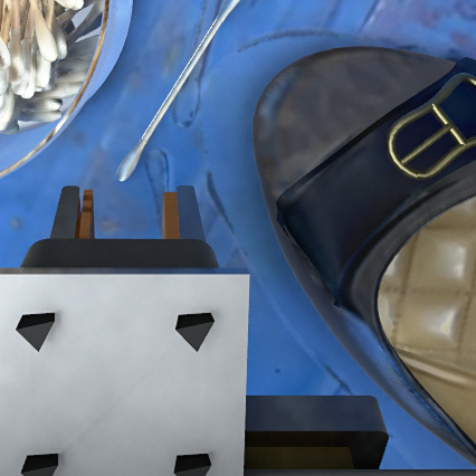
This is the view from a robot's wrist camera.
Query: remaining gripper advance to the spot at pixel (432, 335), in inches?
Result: 0.8 in forward.
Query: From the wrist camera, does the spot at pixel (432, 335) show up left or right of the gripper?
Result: Looks like right.
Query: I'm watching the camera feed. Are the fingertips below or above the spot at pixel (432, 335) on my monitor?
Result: The fingertips appear above the spot at pixel (432, 335) in the photo.
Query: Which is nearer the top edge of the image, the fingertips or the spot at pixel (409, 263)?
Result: The fingertips are closer to the top edge than the spot at pixel (409, 263).
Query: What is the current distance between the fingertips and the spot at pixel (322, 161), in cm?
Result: I'd put it at 5.4 cm.
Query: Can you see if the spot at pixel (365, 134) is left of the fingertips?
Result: No.
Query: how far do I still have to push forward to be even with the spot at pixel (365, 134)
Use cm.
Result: Approximately 2.2 cm.
